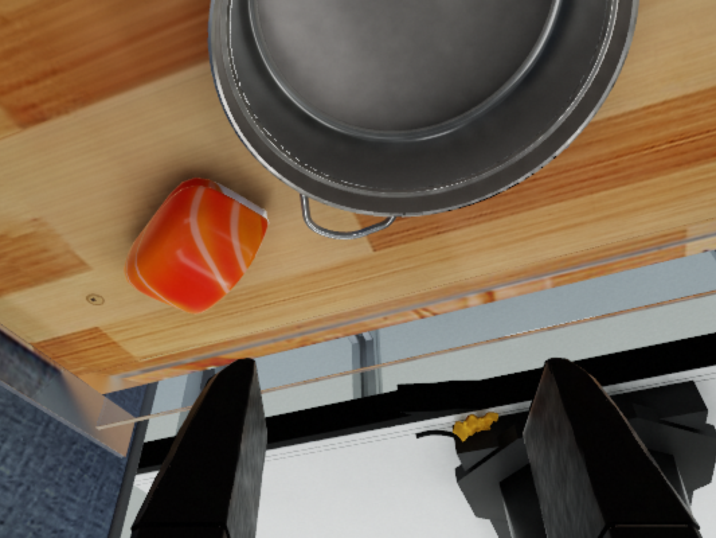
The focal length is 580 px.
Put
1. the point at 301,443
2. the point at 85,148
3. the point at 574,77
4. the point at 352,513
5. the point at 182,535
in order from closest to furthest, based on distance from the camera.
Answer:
the point at 182,535, the point at 574,77, the point at 85,148, the point at 301,443, the point at 352,513

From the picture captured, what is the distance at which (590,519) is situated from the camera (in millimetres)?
91

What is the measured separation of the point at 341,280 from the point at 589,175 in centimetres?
10.6

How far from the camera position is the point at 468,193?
17.6 centimetres

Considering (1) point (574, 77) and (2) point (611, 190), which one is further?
(2) point (611, 190)

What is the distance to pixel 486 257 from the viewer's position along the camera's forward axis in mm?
241

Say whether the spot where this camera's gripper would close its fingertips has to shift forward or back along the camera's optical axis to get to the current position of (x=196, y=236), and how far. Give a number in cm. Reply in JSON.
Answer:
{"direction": "forward", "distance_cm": 7.8}

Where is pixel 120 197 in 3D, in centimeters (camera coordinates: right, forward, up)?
(-8.8, 21.3, 2.7)

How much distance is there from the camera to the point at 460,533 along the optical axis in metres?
0.49

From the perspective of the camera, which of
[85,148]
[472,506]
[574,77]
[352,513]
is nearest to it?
[574,77]

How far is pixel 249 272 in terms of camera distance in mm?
244

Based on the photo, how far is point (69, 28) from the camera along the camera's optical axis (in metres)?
0.17

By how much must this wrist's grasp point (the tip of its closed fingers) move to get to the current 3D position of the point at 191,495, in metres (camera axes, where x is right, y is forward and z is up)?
(-0.033, -0.030, -0.005)

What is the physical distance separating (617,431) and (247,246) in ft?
0.45

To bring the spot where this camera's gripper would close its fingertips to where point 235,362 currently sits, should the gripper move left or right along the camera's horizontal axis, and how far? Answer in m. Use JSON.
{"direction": "left", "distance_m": 0.031}

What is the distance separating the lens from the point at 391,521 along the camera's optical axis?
47.1cm

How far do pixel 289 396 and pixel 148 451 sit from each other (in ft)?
3.19

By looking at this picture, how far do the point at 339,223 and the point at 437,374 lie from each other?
44.20 inches

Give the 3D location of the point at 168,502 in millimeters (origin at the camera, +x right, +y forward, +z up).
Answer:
(-28, 87, -35)

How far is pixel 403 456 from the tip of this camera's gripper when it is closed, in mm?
287

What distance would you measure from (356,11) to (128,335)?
18.8 centimetres

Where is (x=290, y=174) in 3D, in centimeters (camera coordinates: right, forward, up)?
(-1.9, 16.5, 2.7)

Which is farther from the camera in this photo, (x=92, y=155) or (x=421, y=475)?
(x=421, y=475)

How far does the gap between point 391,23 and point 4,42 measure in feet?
0.37

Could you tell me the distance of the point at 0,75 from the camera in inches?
6.97

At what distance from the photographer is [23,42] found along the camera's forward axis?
0.557ft

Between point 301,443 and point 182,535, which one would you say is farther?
point 301,443
